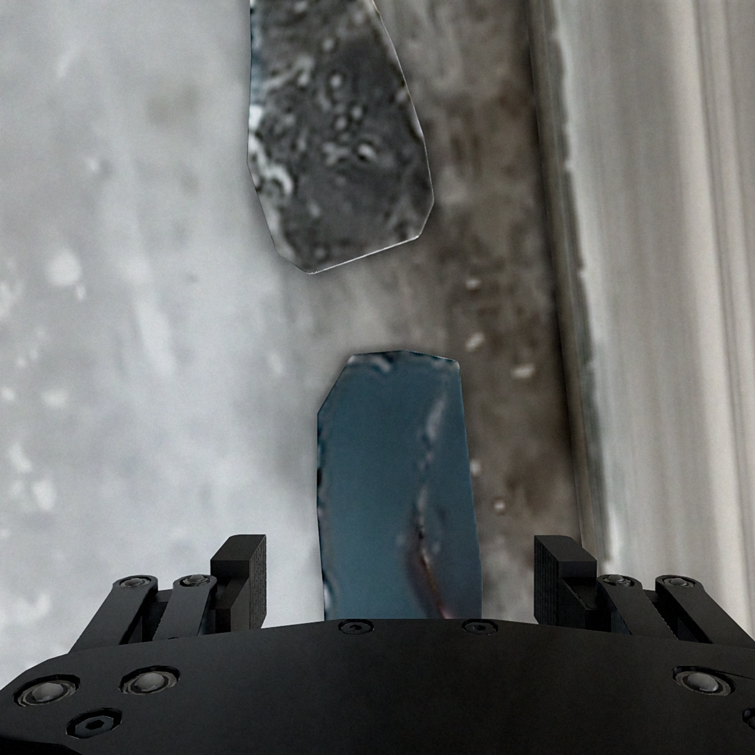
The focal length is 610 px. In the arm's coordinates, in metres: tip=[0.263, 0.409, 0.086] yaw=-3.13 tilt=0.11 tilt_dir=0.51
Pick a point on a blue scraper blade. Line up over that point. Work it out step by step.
Blue scraper blade: at (387, 527)
Where the gripper would land: (408, 526)
Error right in the image: about -0.006 m
Error up in the image: about 0.000 m
Image right, in the arm's axes = (cos(yaw), sin(yaw)) = (cos(-3.13), sin(-3.13)) = (-1.000, -0.012)
Image up, in the arm's axes = (-sin(yaw), cos(yaw)) = (0.012, -1.000)
Move = error right * image right + error up * image up = -0.006 * (-1.000, -0.012) + 0.000 * (0.012, -1.000) = (0.006, 0.000) m
New position = tip + move = (0.263, 0.409) + (0.006, 0.000) = (0.269, 0.409) m
Length of the move = sqrt(0.006^2 + 0.000^2) = 0.006 m
Lined up before the move (within 0.02 m)? 0.006 < 0.02, so yes
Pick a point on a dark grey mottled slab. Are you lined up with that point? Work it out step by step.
Dark grey mottled slab: at (349, 113)
Where the gripper would land: (408, 526)
Error right in the image: about -0.015 m
Error up in the image: about 0.108 m
Image right, in the arm's axes = (cos(yaw), sin(yaw)) = (cos(-3.13), sin(-3.13)) = (-1.000, -0.012)
Image up, in the arm's axes = (-sin(yaw), cos(yaw)) = (0.012, -1.000)
Move = error right * image right + error up * image up = -0.015 * (-1.000, -0.012) + 0.108 * (0.012, -1.000) = (0.016, -0.108) m
New position = tip + move = (0.263, 0.409) + (0.016, -0.108) = (0.279, 0.301) m
Length of the move = sqrt(0.016^2 + (-0.108)^2) = 0.109 m
Lined up (within 0.02 m)? 0.109 >= 0.02, so no
